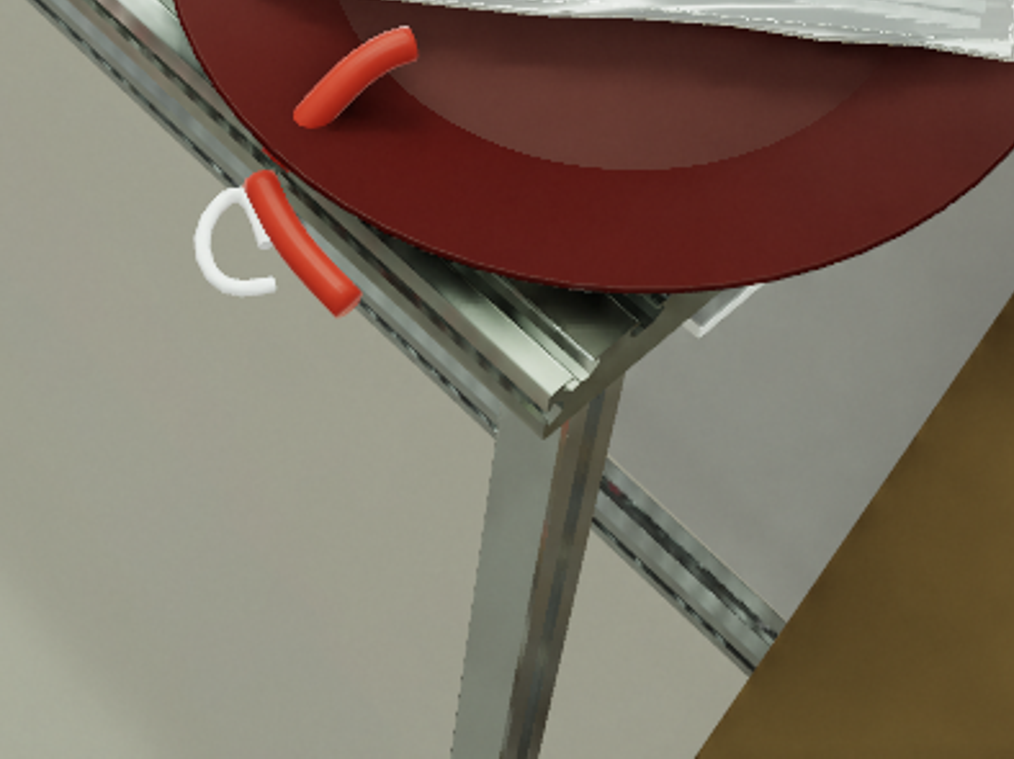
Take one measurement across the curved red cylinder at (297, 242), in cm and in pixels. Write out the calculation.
Physical span ~ 5.7 cm
Endpoints: (249, 176), (349, 313)
Apparent span = sqrt((349 - 249)**2 + (313 - 176)**2) = 170 px
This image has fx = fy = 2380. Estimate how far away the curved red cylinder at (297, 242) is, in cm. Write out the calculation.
Distance from the camera = focal length * physical span / apparent span = 2380 * 5.7 / 170 = 79.8 cm
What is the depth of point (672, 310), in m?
0.776
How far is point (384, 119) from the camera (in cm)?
78.9
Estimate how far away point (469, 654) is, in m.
1.006
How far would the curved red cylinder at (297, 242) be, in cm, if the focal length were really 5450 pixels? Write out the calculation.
Distance from the camera = focal length * physical span / apparent span = 5450 * 5.7 / 170 = 182.7 cm
